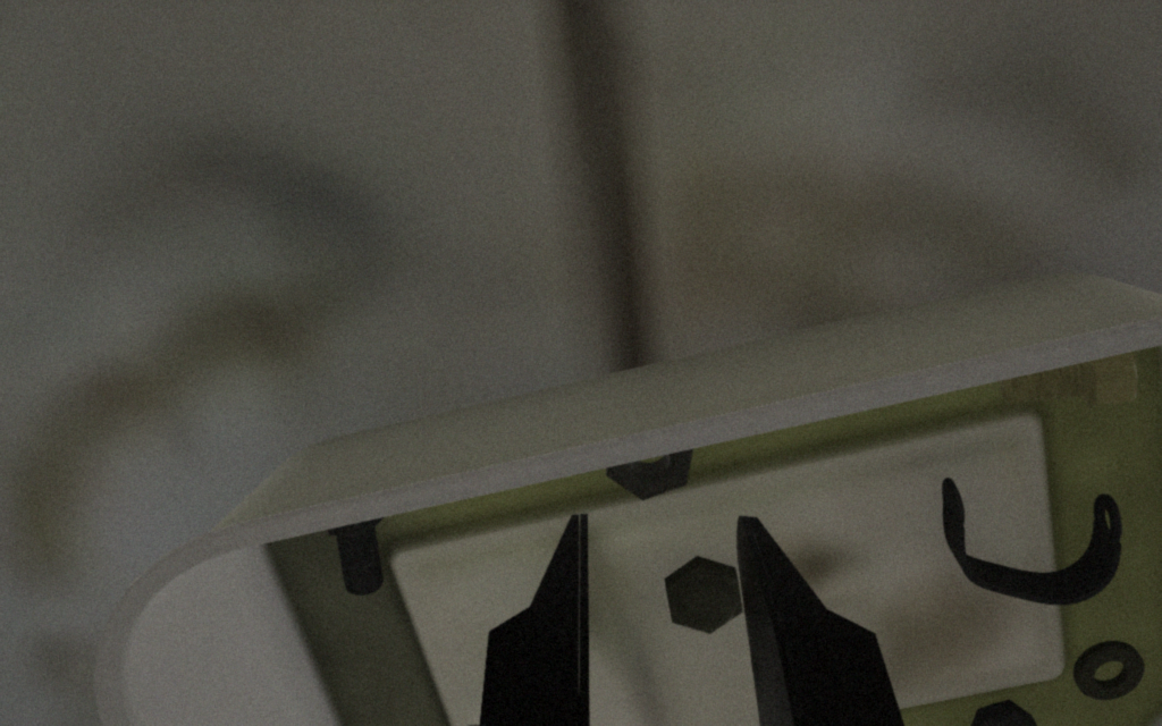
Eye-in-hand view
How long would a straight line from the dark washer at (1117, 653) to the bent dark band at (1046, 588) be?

~27 mm

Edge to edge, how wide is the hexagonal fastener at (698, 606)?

~13 mm

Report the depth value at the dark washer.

~216 mm

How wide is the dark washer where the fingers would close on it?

~13 mm

